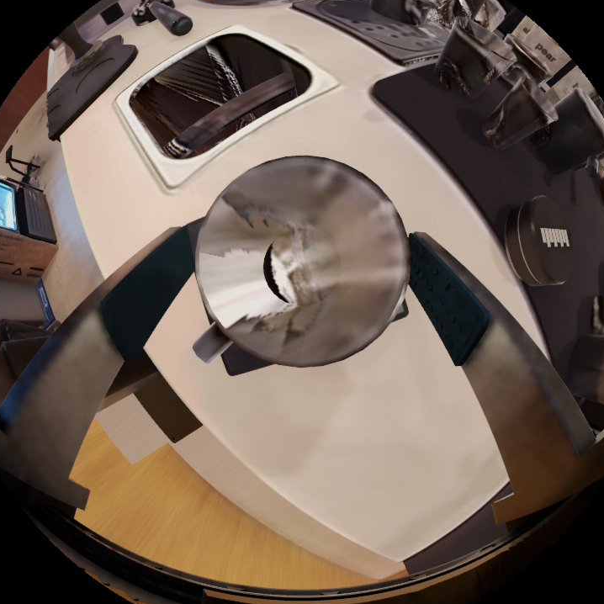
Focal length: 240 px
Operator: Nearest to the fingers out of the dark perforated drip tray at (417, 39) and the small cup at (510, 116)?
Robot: the small cup
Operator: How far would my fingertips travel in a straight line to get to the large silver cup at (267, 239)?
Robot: about 1.7 centimeters
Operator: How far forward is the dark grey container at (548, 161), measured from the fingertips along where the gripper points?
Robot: about 10.0 centimeters
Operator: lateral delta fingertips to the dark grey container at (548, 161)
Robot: 25.5 centimeters right
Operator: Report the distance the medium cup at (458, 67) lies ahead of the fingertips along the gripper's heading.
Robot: about 11.1 centimeters
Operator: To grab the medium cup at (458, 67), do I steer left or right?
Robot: right
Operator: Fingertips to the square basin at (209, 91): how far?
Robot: about 28.1 centimeters
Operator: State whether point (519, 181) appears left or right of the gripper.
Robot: right
